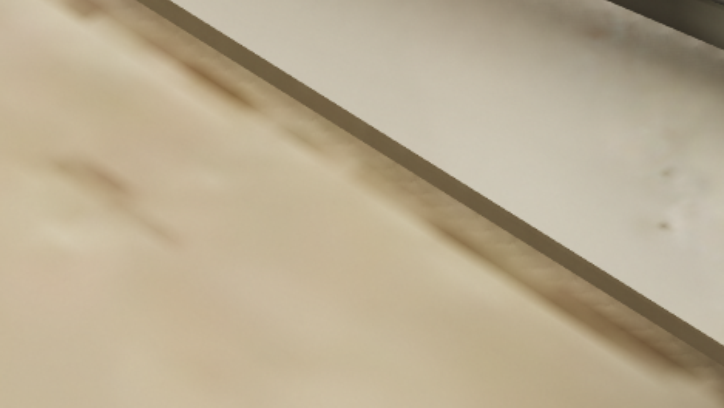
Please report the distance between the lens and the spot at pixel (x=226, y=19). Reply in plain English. The spot at pixel (x=226, y=19) appears at a camera distance of 20.7 inches.
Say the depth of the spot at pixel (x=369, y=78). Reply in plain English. The estimated depth of the spot at pixel (x=369, y=78) from the camera is 20.4 inches.
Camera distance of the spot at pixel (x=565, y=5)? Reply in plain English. Seen from the camera, the spot at pixel (x=565, y=5) lies at a depth of 20.7 inches.
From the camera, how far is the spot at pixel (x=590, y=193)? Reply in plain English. The z-distance from the camera to the spot at pixel (x=590, y=193) is 19.9 inches.
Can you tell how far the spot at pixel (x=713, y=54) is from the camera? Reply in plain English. In this image, the depth of the spot at pixel (x=713, y=54) is roughly 20.4 inches.
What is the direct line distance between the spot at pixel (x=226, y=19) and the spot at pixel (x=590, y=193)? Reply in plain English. The estimated distance from the spot at pixel (x=590, y=193) to the spot at pixel (x=226, y=19) is 1.7 inches.
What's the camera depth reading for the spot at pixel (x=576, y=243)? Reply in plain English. The distance from the camera to the spot at pixel (x=576, y=243) is 19.7 inches.
